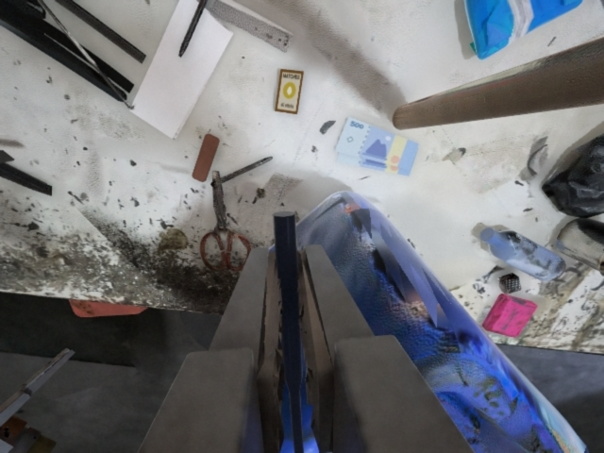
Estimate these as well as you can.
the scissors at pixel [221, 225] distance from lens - 0.485 m
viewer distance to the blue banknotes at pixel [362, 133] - 0.437 m
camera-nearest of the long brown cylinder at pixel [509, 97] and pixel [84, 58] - the long brown cylinder at pixel [509, 97]
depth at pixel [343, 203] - 0.379 m
